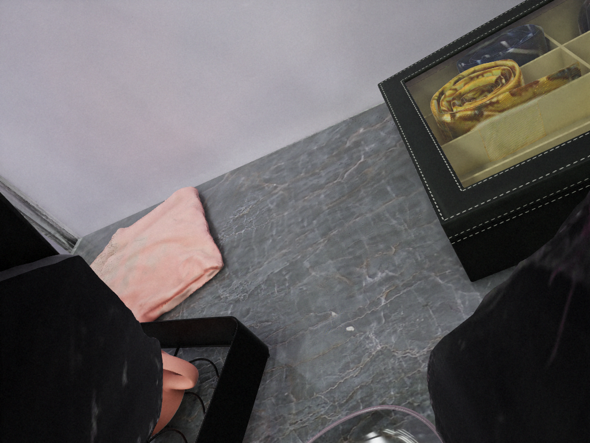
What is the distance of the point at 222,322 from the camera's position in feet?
1.352

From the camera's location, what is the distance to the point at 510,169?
1.080 ft

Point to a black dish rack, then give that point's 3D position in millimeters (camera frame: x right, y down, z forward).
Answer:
(237,402), at (-47, 149, 370)

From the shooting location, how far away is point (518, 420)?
2.33 inches

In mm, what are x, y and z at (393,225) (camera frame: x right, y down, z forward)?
(103, 5, 469)

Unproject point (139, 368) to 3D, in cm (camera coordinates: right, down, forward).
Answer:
(-2.8, 2.6, 8.1)

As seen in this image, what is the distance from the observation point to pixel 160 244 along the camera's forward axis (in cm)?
65.5

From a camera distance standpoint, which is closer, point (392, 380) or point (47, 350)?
point (47, 350)

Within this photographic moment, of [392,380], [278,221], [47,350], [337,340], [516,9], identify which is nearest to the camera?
[47,350]

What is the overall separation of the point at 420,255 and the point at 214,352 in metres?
0.244

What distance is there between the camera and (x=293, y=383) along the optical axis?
0.407 metres

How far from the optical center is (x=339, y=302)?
44.1 cm

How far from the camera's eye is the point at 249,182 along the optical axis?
0.692 m

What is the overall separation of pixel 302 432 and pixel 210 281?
0.256 m

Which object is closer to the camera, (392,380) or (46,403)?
(46,403)

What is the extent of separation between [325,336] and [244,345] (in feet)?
0.265

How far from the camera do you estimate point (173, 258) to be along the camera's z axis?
61.1 centimetres

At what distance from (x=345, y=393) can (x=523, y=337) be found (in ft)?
1.114
